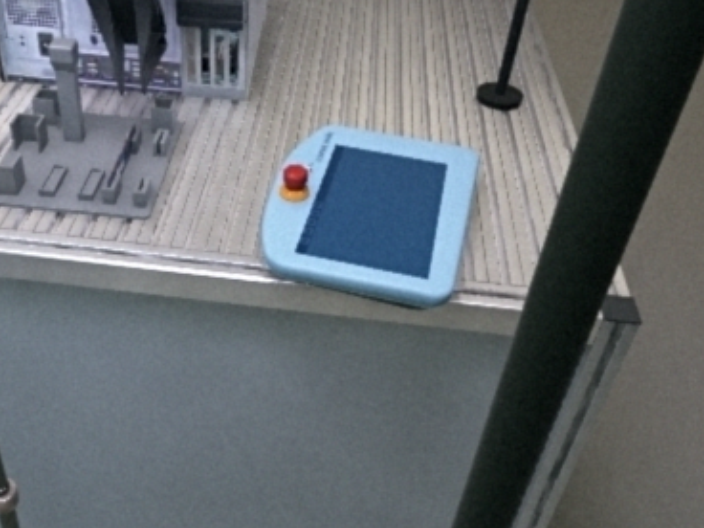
depth to the teach pendant at pixel (x=396, y=201) = 93.9 cm
the grey fixture tray at pixel (x=69, y=169) observed depth = 98.6 cm
the point at (x=188, y=475) vs the point at (x=46, y=276) farther = the point at (x=188, y=475)
camera range to the point at (x=655, y=242) = 242.0 cm
real distance the grey fixture tray at pixel (x=69, y=169) to the teach pendant at pixel (x=396, y=201) = 41.1 cm
depth of the point at (x=58, y=439) = 110.7 cm
the point at (x=12, y=427) depth = 109.6 cm
the point at (x=146, y=416) camera depth = 106.4 cm
